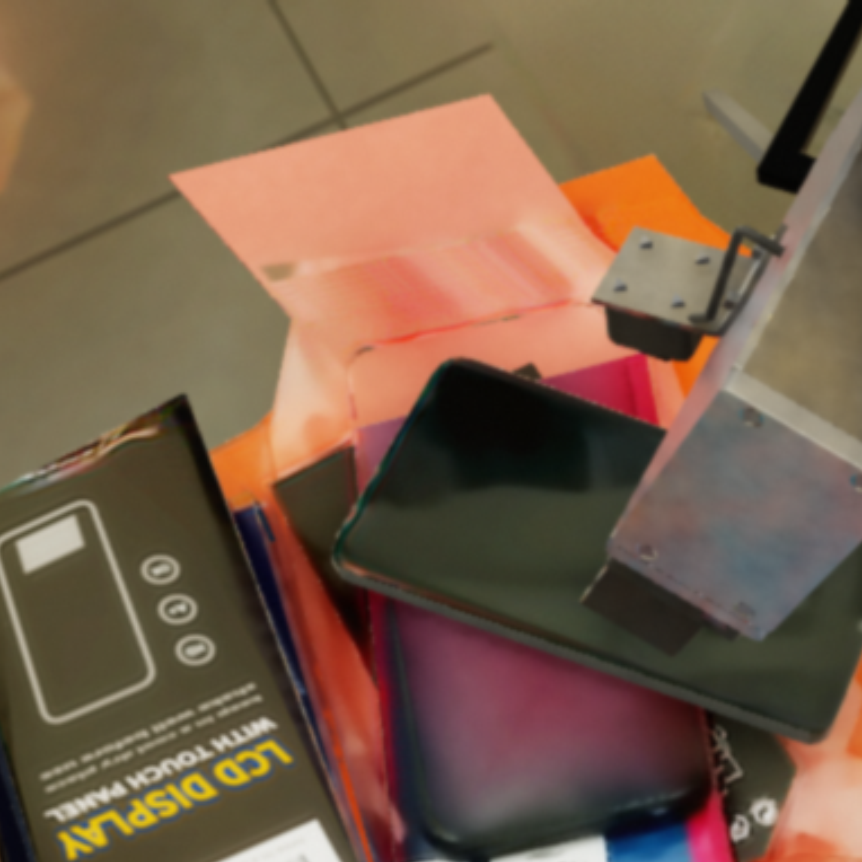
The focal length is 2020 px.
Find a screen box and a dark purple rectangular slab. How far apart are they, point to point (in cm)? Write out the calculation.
Screen box: at (147, 727), depth ≈ 55.0 cm
Dark purple rectangular slab: at (540, 766), depth ≈ 57.9 cm
Offset in the image plane ≈ 10.8 cm
Depth offset = 57.9 − 55.0 = 2.9 cm
Total distance = √(offset in the image plane² + depth offset²) = √(10.8² + 2.9²) = 11.2 cm
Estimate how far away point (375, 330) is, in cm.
67.2
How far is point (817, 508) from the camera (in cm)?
42.8
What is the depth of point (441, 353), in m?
0.664
